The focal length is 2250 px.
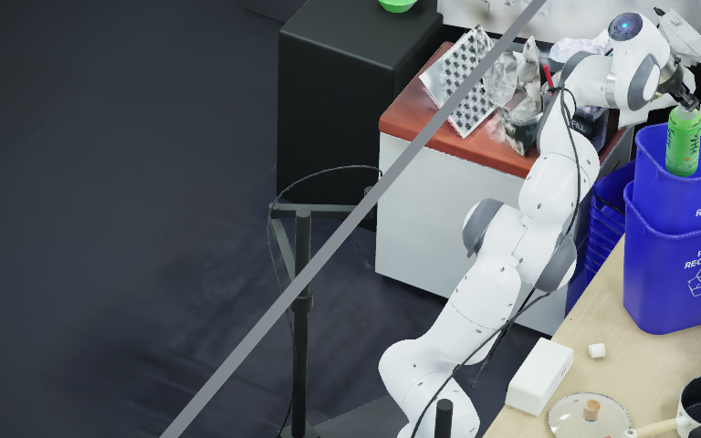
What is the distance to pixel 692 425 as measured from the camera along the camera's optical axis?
14.905ft

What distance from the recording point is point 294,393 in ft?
14.66

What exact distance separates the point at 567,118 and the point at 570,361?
709 millimetres

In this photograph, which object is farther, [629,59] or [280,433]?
[280,433]

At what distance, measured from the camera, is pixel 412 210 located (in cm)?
585.1

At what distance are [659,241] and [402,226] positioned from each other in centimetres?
135.3

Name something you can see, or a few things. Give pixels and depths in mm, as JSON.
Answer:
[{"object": "white box", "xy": [544, 366], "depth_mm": 4675}]

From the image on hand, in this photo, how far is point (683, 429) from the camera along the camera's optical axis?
4576mm

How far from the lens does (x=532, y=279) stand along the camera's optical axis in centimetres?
407.4

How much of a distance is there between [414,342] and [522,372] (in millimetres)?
577

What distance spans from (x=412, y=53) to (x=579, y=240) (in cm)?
68.7

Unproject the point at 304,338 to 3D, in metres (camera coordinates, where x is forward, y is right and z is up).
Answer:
(4.415, -0.091, -0.236)

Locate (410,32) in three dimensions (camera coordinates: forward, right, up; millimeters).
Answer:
(5982, 159, 497)

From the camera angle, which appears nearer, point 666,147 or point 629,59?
point 629,59

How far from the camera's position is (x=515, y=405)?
4644mm

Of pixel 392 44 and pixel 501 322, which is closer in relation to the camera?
pixel 501 322

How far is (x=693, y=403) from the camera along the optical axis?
4.67 meters

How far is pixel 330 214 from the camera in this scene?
4.53 meters
